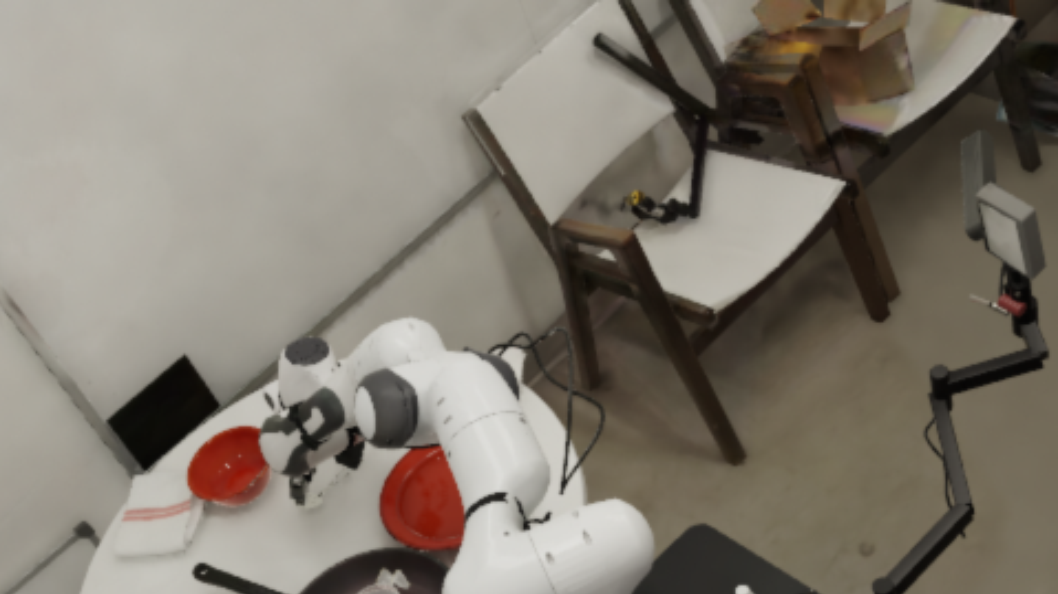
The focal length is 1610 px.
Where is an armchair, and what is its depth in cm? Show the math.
Position in the image: (579, 135)
Endpoints: (559, 281), (832, 160)
Size in pixels = √((832 − 559)² + (281 − 160)²) = 299 px
Physical size ≈ 60.3 cm
Distance from the camera = focal length × physical size / size in pixels = 1610 × 60.3 / 299 = 324.7 cm
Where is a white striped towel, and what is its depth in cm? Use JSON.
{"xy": [151, 526], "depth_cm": 285.0}
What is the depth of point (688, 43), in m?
3.644
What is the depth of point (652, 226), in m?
3.439
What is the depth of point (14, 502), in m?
3.092
